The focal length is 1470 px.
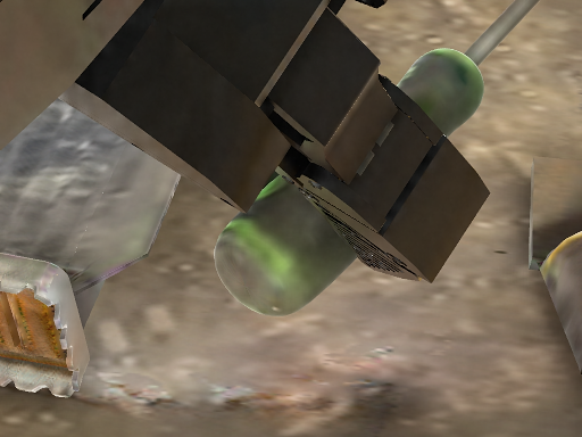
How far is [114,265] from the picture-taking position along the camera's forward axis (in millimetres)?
406

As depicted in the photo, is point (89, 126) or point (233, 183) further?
point (89, 126)

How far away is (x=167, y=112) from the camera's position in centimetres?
20.6

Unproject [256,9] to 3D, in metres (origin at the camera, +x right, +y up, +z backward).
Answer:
(-0.005, 0.030, -0.210)

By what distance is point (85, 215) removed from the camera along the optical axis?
0.420 m

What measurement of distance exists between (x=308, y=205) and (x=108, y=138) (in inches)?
4.10

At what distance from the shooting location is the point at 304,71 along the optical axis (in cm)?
24.3

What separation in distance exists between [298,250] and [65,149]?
114 millimetres

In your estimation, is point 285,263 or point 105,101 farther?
point 285,263

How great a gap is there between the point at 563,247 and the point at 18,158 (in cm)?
16.9

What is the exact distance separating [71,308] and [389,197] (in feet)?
0.442

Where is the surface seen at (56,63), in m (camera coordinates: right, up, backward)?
(-0.012, 0.008, -0.075)

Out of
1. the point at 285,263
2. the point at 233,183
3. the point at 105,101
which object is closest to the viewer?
the point at 105,101

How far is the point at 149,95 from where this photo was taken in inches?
7.99

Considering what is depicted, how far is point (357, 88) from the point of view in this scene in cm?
25.3

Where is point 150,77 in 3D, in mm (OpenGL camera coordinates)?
(-19, 19, -202)

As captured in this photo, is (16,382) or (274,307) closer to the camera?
(274,307)

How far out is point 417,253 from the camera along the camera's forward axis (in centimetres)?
31.3

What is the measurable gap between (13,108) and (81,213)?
13.70 inches

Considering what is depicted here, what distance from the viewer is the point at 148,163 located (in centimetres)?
43.2

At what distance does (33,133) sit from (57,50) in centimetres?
38.1

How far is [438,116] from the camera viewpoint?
39.1 cm

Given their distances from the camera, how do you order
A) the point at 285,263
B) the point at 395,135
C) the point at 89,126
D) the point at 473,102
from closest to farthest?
the point at 395,135
the point at 285,263
the point at 473,102
the point at 89,126
